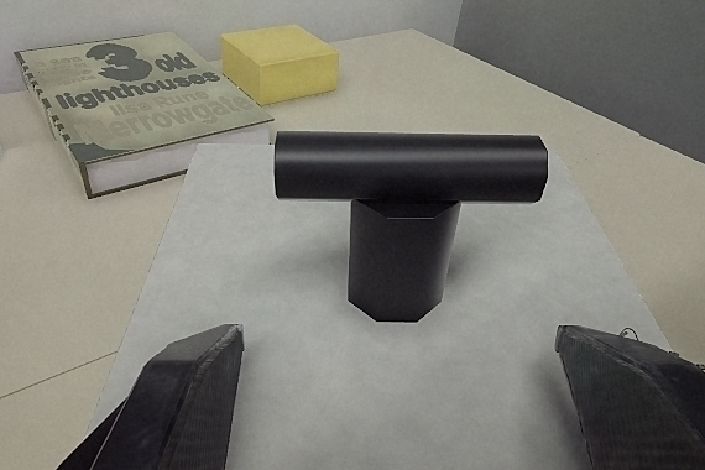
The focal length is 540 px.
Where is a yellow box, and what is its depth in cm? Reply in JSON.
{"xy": [261, 61], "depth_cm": 54.9}
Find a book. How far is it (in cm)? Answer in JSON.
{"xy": [140, 113], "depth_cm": 47.0}
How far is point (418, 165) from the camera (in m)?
0.10
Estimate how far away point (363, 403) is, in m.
0.11
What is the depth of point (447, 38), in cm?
91.4
